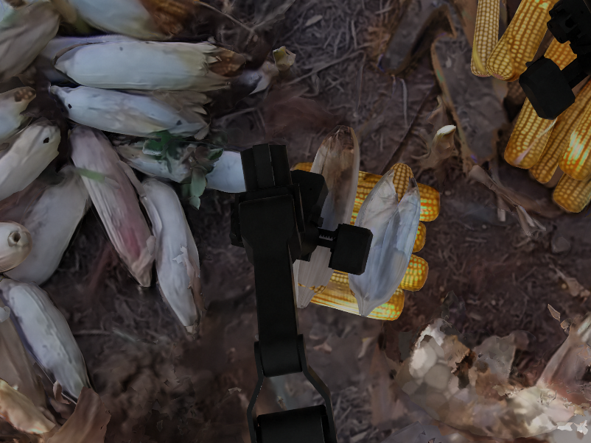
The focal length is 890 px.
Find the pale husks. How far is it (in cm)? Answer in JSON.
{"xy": [423, 371], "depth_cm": 130.8}
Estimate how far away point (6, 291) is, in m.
1.239
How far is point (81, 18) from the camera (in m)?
1.276
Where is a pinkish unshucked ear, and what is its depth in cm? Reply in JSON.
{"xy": [93, 153], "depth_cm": 125.4}
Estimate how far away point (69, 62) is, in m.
1.245
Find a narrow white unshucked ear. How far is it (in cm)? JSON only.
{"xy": [168, 204], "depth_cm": 128.9}
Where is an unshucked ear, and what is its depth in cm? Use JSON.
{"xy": [86, 65], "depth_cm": 122.7}
